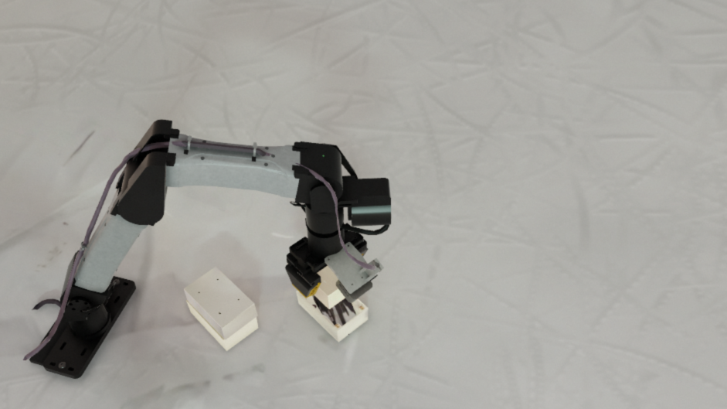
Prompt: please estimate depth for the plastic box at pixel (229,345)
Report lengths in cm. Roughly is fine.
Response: 133 centimetres.

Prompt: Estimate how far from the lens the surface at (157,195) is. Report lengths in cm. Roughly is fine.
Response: 108 centimetres.

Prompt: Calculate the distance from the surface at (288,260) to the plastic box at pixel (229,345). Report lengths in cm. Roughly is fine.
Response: 20 centimetres.

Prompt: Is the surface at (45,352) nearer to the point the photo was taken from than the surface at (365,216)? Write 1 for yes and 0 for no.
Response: 0

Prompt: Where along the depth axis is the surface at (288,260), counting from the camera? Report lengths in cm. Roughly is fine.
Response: 125 centimetres.

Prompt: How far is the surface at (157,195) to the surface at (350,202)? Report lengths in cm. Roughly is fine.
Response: 27 centimetres.

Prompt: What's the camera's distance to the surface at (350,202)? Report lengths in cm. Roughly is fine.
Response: 114 centimetres.

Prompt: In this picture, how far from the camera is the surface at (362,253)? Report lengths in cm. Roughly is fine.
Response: 129 centimetres.

